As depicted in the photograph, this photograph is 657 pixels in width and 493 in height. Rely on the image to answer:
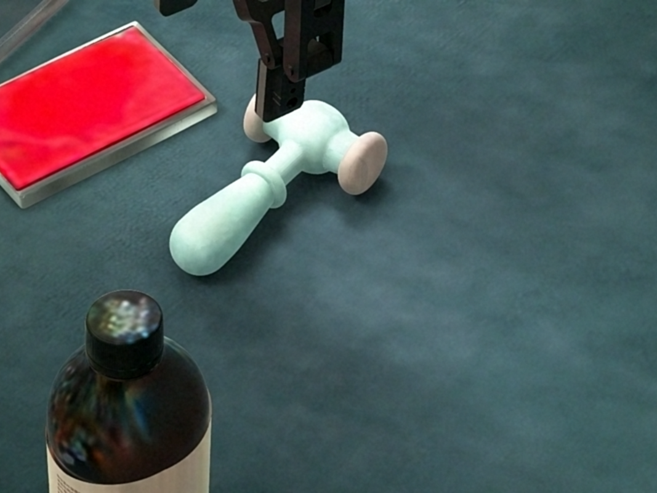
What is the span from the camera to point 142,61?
1274 mm

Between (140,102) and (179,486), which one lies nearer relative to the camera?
(179,486)

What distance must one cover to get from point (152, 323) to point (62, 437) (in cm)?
6.4

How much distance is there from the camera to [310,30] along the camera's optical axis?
1.049 metres

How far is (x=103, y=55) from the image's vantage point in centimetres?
127.6

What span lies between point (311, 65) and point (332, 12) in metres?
0.028

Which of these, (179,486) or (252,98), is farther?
(252,98)

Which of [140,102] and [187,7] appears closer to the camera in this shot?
[187,7]

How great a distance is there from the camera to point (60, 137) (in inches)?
48.58

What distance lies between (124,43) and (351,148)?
0.159m

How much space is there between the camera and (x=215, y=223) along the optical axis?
1166mm

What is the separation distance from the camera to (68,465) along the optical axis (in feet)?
3.103

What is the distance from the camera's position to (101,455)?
0.931 meters

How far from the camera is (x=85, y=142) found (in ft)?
4.042

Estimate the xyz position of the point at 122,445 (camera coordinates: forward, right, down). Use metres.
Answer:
(0.928, -0.080, 0.077)

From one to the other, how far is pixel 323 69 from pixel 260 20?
1.41 inches

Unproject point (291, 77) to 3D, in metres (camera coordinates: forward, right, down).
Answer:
(1.069, -0.017, -0.076)
